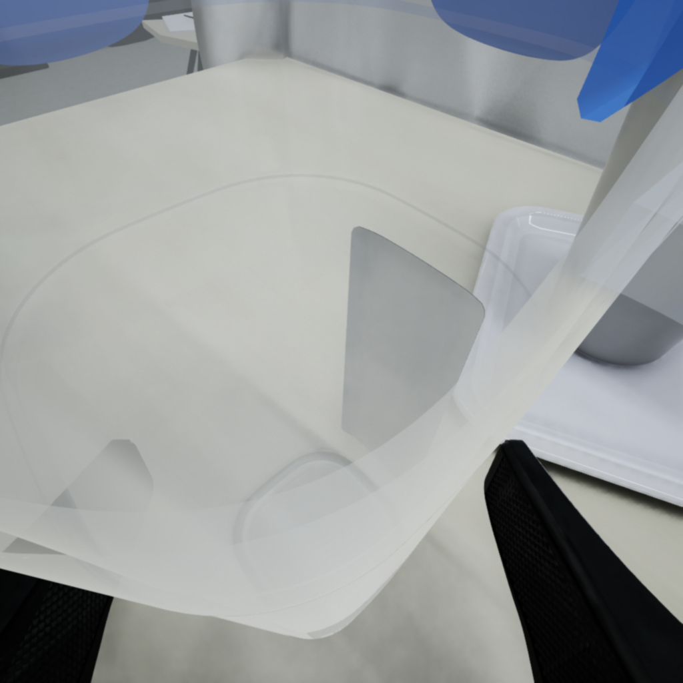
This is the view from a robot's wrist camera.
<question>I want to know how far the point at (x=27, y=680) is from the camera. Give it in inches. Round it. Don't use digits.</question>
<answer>Three inches.</answer>
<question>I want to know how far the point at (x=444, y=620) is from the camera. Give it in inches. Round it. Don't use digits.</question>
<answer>Six inches.</answer>
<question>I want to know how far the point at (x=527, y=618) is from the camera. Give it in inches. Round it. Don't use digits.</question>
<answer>Four inches.</answer>
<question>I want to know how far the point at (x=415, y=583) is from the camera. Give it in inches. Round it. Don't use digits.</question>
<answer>Six inches.</answer>
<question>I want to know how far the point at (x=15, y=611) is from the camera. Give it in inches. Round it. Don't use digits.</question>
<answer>Three inches.</answer>
